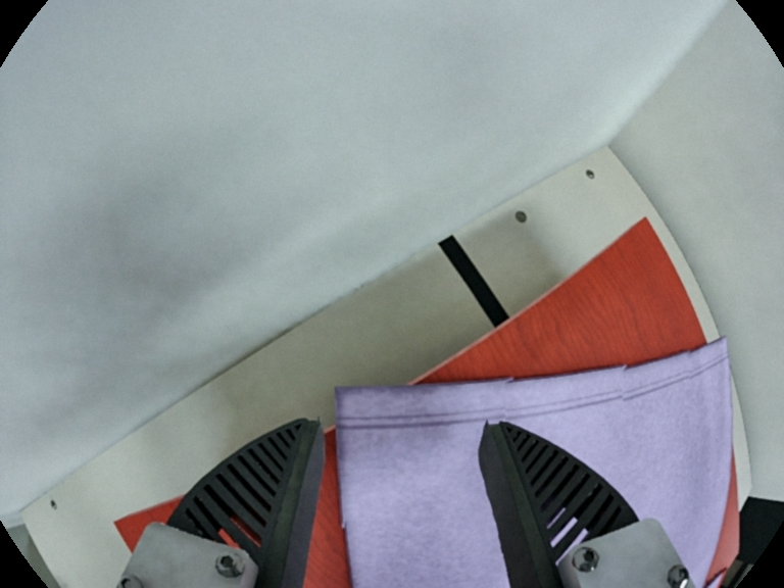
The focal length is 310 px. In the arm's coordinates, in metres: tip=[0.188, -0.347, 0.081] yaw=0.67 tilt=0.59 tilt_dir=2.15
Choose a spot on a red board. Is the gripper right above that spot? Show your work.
Red board: pixel (638, 283)
Spot straight below the gripper: (397, 431)
Error right in the picture ≈ 0.165 m
Error up in the picture ≈ 0.077 m
Picture right, in the arm's axes = (cos(yaw), sin(yaw)) = (cos(0.67), sin(0.67)) = (0.784, 0.621)
Picture up, in the arm's axes = (-sin(yaw), cos(yaw)) = (-0.621, 0.784)
Move = error right · picture right + error up · picture up = 0.165 · (0.784, 0.621) + 0.077 · (-0.621, 0.784) = (0.082, 0.163) m
New position = tip + move = (0.188, -0.347) + (0.082, 0.163) = (0.270, -0.184) m
Distance to move = √(0.082² + 0.163²) = 0.182 m
Lined up (within 0.02 m)? 0.182 ≥ 0.02, so no
